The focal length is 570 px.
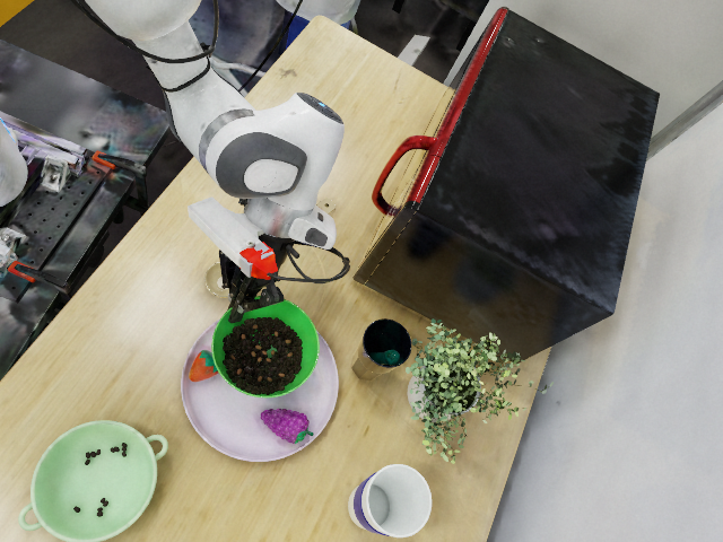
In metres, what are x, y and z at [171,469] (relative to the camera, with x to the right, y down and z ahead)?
(-0.279, 0.291, 0.834)

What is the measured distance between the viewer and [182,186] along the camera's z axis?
3.382 ft

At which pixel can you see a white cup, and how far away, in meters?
(389,501), 0.883 meters

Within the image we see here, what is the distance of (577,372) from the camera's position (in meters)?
1.025

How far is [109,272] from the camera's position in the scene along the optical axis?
0.933 m

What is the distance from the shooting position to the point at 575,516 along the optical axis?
819mm

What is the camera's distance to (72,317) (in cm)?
89.0

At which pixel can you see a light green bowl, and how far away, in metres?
(138, 477), 0.816 metres

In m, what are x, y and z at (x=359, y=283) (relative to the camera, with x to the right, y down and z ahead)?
(-0.003, 0.024, 1.035)

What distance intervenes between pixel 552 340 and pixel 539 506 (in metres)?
0.269

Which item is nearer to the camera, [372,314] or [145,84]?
[372,314]

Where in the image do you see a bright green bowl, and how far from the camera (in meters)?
(287, 318), 0.906 meters

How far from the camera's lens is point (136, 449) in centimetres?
82.5

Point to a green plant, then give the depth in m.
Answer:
(436, 385), 0.828 m

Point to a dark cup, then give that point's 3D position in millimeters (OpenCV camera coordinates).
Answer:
[385, 329], at (39, 92, 903)

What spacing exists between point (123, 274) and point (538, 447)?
777 millimetres

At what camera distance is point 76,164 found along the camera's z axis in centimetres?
98.1

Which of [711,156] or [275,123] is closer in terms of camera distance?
[275,123]

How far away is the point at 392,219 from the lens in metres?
0.841

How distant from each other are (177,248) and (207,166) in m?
0.360

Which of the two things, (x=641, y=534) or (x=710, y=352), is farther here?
(x=710, y=352)

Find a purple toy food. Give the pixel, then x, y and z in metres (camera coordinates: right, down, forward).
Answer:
(289,421), at (-0.108, 0.228, 0.859)

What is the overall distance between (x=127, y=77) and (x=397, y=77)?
127.6 cm
